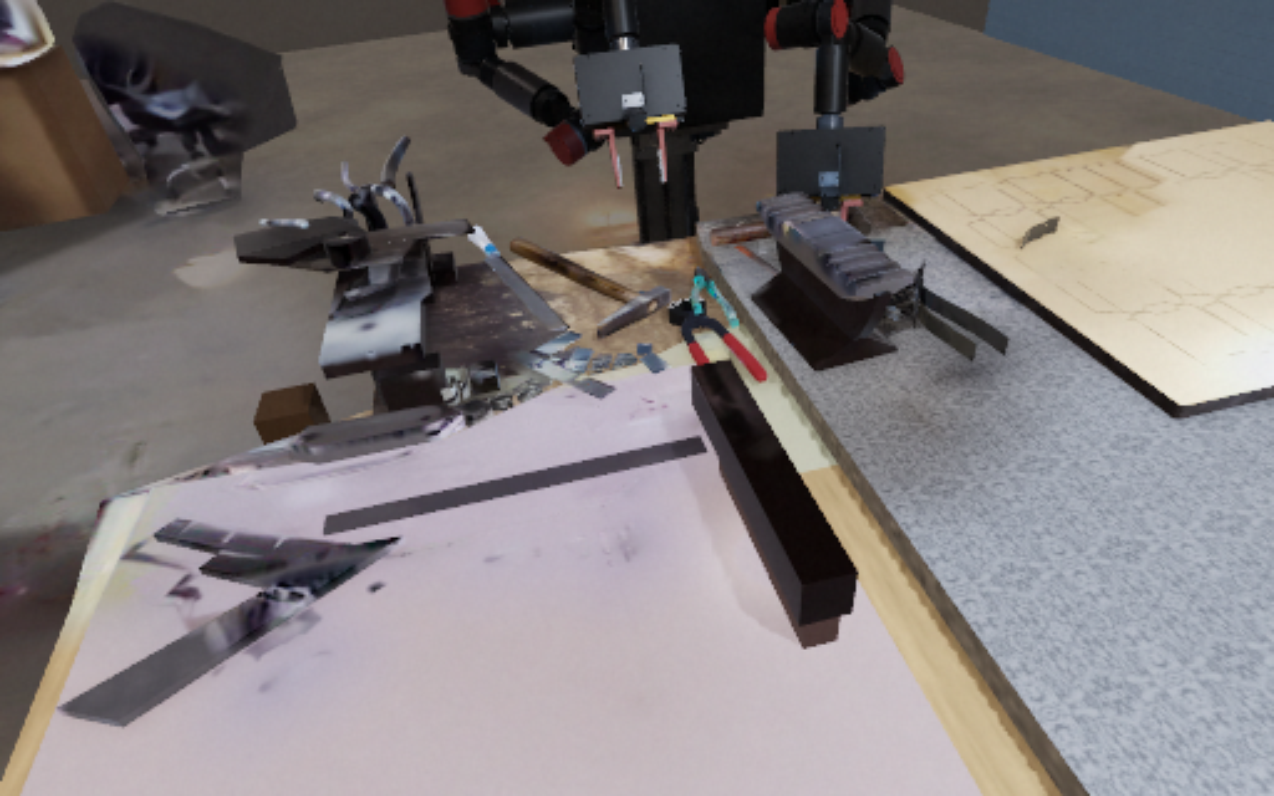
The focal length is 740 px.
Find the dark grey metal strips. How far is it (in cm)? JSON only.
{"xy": [287, 575], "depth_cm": 69.8}
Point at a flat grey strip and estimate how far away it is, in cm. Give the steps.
Location: (483, 488)
Edges: (323, 526), (703, 443)
Size in the image = √((703 - 323)² + (526 - 443)²) = 389 px
Actual size ≈ 40.8 cm
Distance from the camera = focal length × actual size / size in the image = 740 × 40.8 / 389 = 77.6 cm
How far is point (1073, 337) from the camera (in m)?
0.86
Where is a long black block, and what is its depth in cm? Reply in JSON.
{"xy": [795, 531], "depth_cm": 59.5}
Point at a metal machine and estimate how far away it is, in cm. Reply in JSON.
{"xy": [396, 297], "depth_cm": 95.4}
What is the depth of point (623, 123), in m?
1.00
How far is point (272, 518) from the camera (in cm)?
77.8
